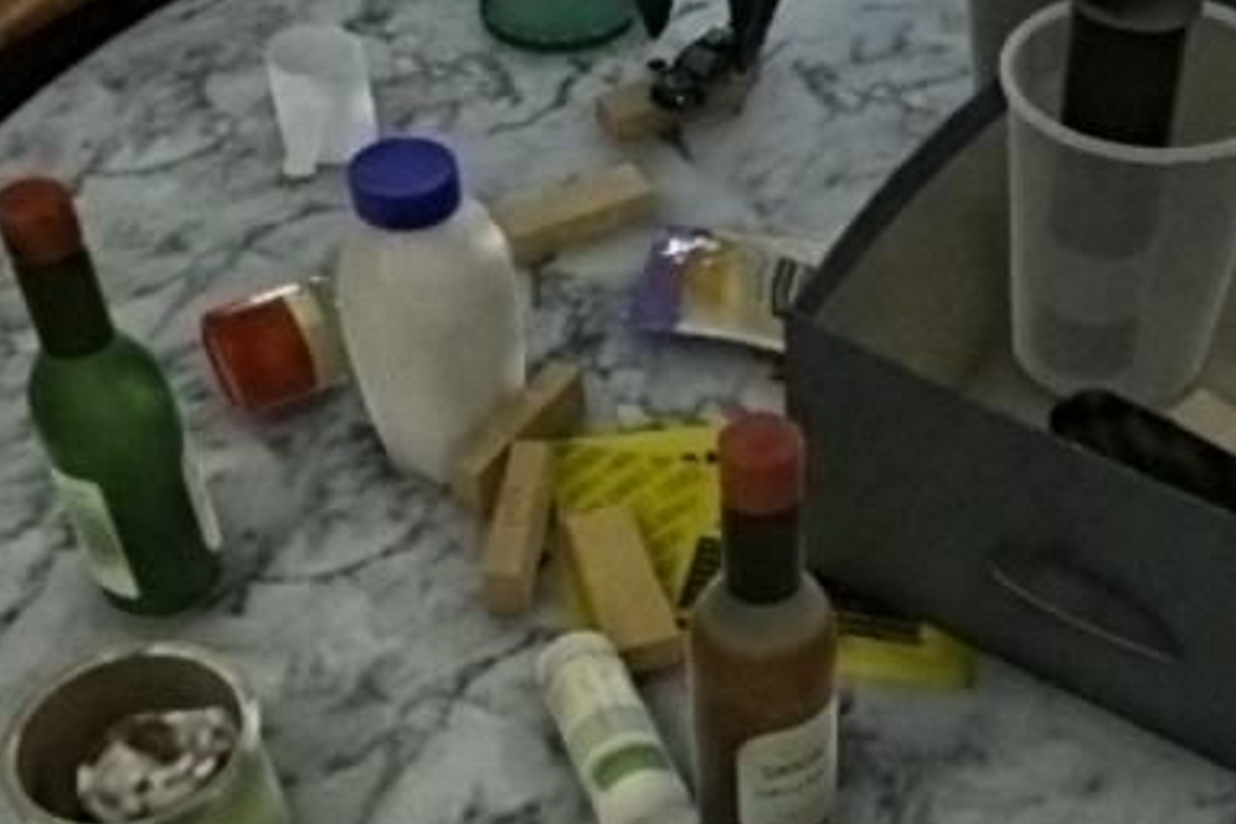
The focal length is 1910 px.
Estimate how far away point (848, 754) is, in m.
0.69
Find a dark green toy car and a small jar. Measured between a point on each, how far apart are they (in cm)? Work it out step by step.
Dark green toy car: at (693, 82), depth ~ 94.0 cm
Small jar: at (307, 326), depth ~ 78.6 cm
Gap across the image ~ 20.5 cm
Depth gap = 94.0 - 78.6 = 15.4 cm
Straight-line distance = sqrt(gap across the image**2 + depth gap**2) = sqrt(20.5**2 + 15.4**2) = 25.6 cm
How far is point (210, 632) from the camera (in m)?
0.72
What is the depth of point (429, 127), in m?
0.95
